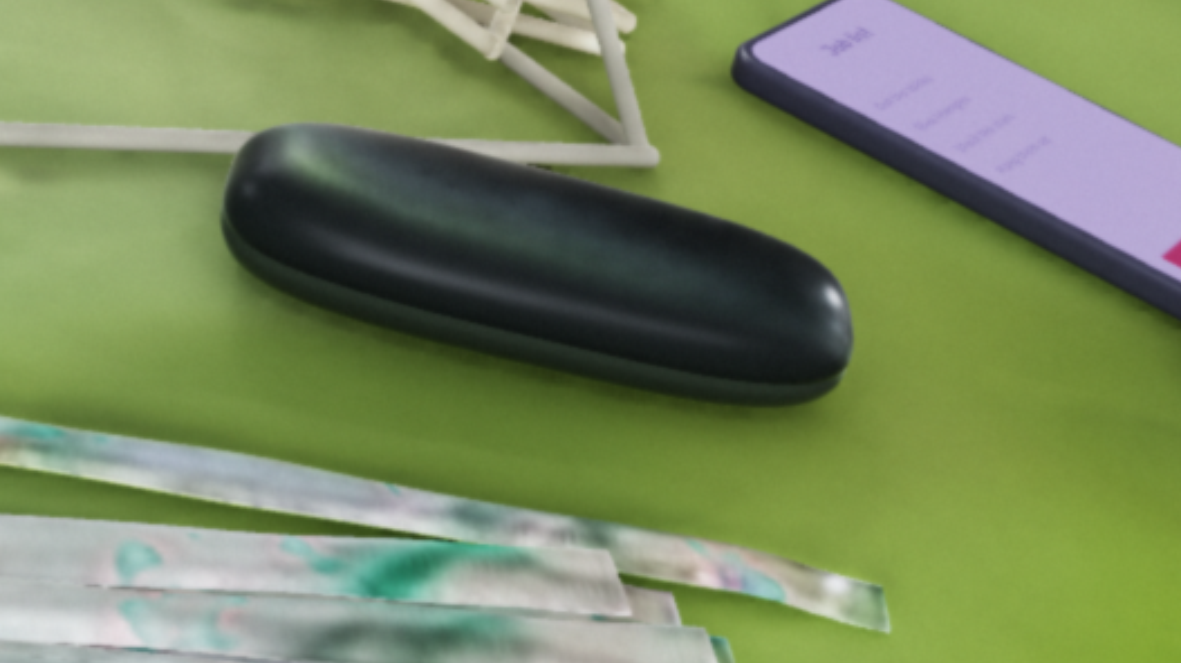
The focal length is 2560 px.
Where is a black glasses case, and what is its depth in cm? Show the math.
Location: (285, 202)
Edges: (224, 190), (853, 347)
Size in the image = √((853 - 224)² + (347 - 190)²) = 648 px
Actual size ≈ 12.8 cm
Distance = focal length × actual size / size in the image = 2560 × 12.8 / 648 = 50.6 cm
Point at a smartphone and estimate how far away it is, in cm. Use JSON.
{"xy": [1034, 182], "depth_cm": 62.0}
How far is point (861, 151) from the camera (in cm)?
62.7
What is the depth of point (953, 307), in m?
0.584
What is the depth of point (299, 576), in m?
0.430
